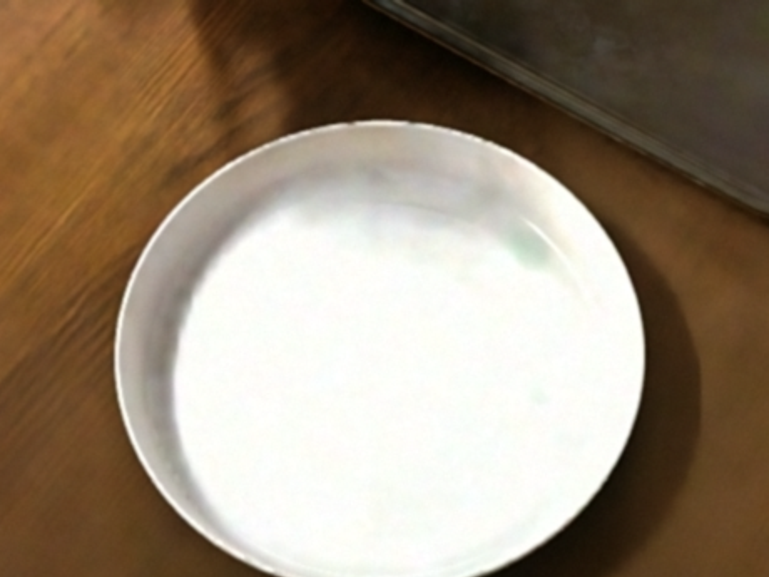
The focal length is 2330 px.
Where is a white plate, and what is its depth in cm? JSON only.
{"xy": [500, 338], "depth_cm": 83.6}
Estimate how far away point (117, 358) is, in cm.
81.1
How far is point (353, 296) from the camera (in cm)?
84.2
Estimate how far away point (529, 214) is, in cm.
85.2
